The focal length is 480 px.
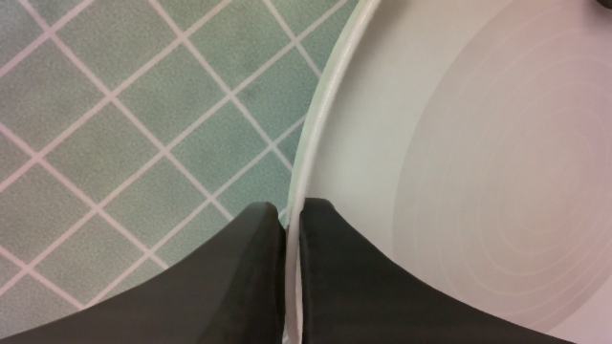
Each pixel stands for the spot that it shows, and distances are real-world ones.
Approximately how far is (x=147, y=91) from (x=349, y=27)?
19.0 centimetres

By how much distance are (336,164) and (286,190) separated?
0.195 m

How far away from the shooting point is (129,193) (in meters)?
0.261

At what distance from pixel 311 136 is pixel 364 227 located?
0.041 m

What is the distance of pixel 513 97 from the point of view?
0.394ft

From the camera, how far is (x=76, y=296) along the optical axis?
267 millimetres

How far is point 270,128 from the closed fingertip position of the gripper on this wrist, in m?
0.187

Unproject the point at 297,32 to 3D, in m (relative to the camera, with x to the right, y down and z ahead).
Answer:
(-0.005, -0.078, 0.270)

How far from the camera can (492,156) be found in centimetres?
12.3

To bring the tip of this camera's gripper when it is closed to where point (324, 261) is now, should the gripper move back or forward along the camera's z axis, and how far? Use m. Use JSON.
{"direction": "back", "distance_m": 0.041}

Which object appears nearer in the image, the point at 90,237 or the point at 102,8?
the point at 102,8

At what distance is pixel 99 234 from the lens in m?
0.262

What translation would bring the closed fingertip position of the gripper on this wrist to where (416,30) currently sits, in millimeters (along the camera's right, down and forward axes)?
(27, -46, 2)

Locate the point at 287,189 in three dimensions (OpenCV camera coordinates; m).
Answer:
(-0.012, 0.011, 0.297)

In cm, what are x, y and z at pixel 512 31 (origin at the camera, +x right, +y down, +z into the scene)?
(4.9, -3.3, 11.3)

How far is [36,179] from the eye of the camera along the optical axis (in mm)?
241

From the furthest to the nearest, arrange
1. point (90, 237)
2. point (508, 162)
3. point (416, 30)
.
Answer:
point (90, 237)
point (508, 162)
point (416, 30)

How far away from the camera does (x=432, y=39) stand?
104 millimetres

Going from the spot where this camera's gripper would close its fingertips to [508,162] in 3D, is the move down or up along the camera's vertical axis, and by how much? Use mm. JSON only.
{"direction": "up", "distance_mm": 19}

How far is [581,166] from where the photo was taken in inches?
5.55

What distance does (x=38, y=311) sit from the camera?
10.30 inches

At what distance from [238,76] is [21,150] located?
11.4cm

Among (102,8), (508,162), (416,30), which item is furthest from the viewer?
(102,8)

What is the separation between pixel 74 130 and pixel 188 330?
230 mm

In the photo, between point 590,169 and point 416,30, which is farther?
point 590,169

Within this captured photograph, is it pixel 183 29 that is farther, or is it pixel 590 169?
pixel 183 29

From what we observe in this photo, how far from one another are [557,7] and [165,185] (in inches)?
8.29
